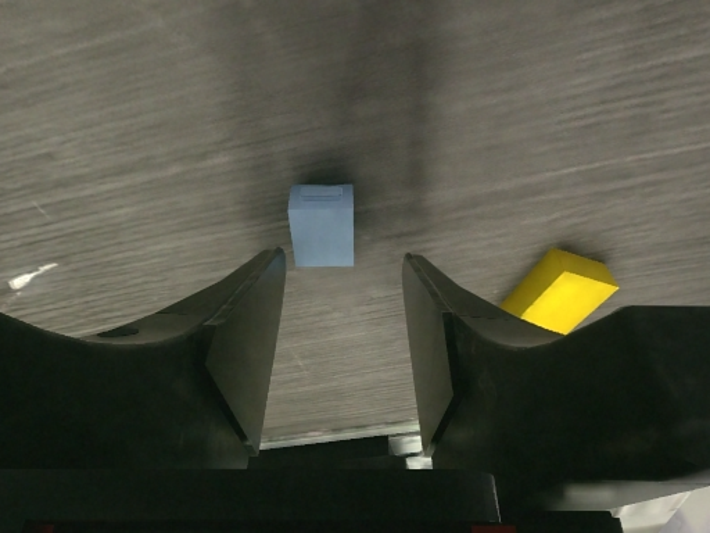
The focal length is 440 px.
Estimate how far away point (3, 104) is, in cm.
12.5
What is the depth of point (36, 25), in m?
0.111
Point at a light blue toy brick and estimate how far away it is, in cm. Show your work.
Location: (330, 236)
Edge pixels: (321, 184), (321, 266)
Apparent size = 266 - 184 = 82 px
Actual size: about 2.8 cm
Distance from the camera = focal length * actual size / apparent size = 440 * 2.8 / 82 = 15.0 cm
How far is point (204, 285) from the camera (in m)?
0.176
